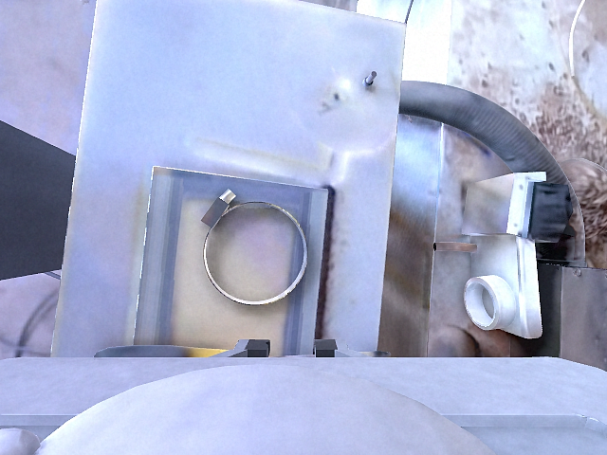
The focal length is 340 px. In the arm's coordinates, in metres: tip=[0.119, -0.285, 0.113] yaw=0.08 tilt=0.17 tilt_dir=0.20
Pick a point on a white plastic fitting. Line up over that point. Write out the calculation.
White plastic fitting: at (537, 207)
Spot straight below the gripper: (274, 307)
Offset right in the picture ≈ 0.341 m
Offset up in the picture ≈ 0.096 m
Picture right, in the arm's axes = (cos(yaw), sin(yaw)) = (cos(0.08), sin(0.08)) = (0.997, 0.080)
Picture up, in the arm's axes = (-sin(yaw), cos(yaw)) = (-0.080, 0.997)
Move = offset right × picture right + offset up × picture up = 0.341 × (0.997, 0.080) + 0.096 × (-0.080, 0.997) = (0.332, 0.123) m
New position = tip + move = (0.119, -0.285) + (0.332, 0.123) = (0.451, -0.162) m
Distance to move = √(0.332² + 0.123²) = 0.354 m
Already lined up (within 0.02 m)? 0.354 ≥ 0.02, so no
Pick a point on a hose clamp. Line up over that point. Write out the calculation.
Hose clamp: at (215, 208)
Spot straight below the gripper: (274, 307)
Offset right in the picture ≈ -0.045 m
Offset up in the picture ≈ 0.079 m
Picture right, in the arm's axes = (cos(yaw), sin(yaw)) = (cos(0.08), sin(0.08)) = (0.997, 0.080)
Picture up, in the arm's axes = (-sin(yaw), cos(yaw)) = (-0.080, 0.997)
Move = offset right × picture right + offset up × picture up = -0.045 × (0.997, 0.080) + 0.079 × (-0.080, 0.997) = (-0.051, 0.075) m
New position = tip + move = (0.119, -0.285) + (-0.051, 0.075) = (0.068, -0.210) m
Distance to move = √((-0.051)² + 0.075²) = 0.091 m
Already lined up (within 0.02 m)? 0.091 ≥ 0.02, so no
